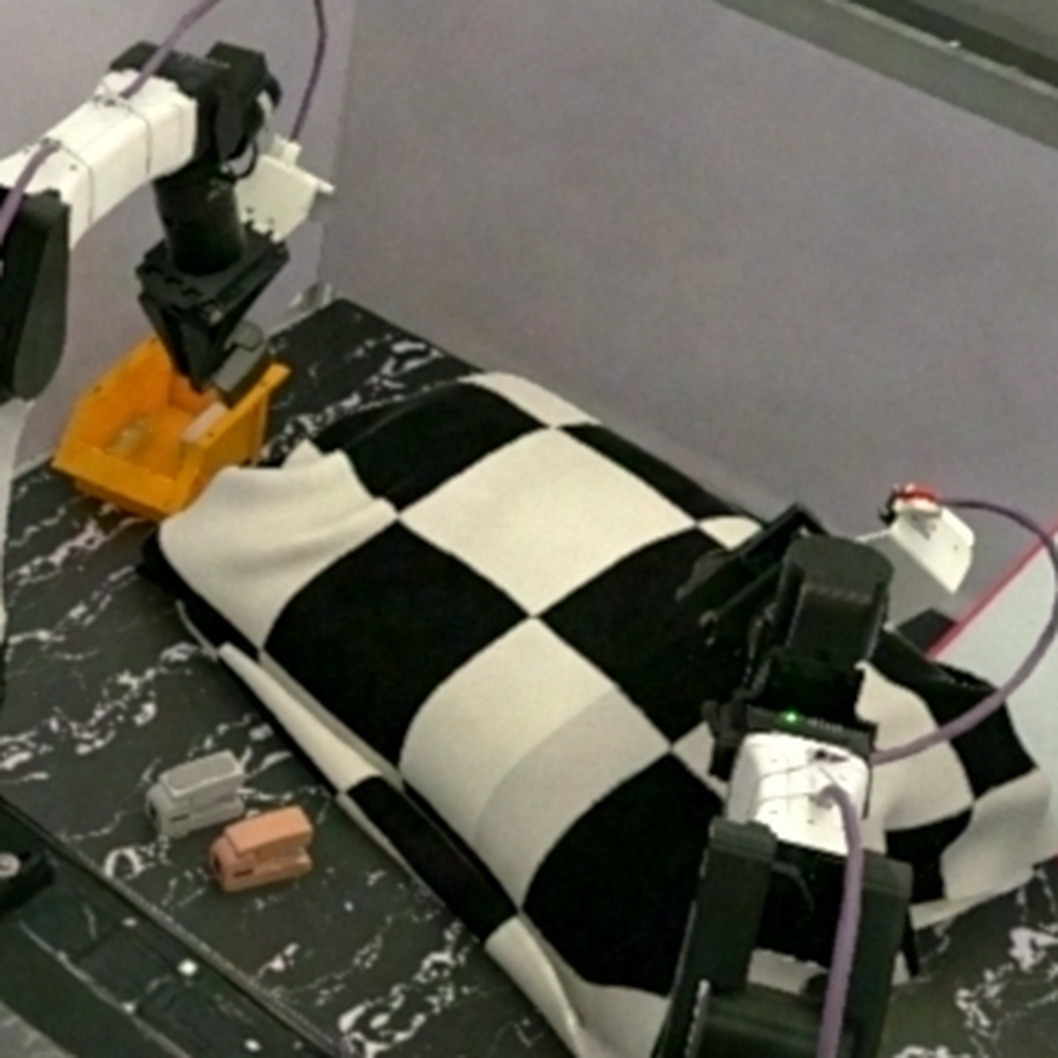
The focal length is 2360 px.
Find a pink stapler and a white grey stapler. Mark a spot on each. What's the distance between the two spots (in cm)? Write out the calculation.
Pink stapler: pixel (233, 861), depth ~ 160.1 cm
White grey stapler: pixel (202, 782), depth ~ 164.1 cm
Difference in the image plane ~ 5.3 cm
Depth difference = 164.1 - 160.1 = 4.0 cm
Total distance = sqrt(difference in the image plane**2 + depth difference**2) = sqrt(5.3**2 + 4.0**2) = 6.6 cm
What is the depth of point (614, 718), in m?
1.585
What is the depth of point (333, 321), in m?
2.209
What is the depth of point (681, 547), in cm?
168.3
